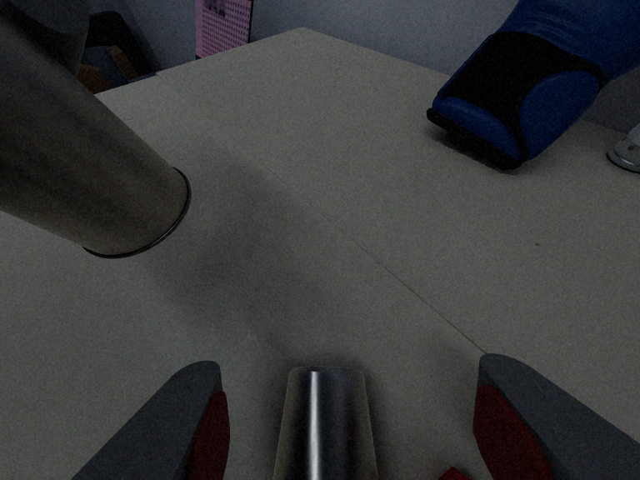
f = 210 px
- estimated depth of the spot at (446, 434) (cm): 13.5
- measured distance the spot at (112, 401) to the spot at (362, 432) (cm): 17.4
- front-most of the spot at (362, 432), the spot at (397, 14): spot at (362, 432)
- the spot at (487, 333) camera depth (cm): 16.5
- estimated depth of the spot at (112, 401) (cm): 14.8
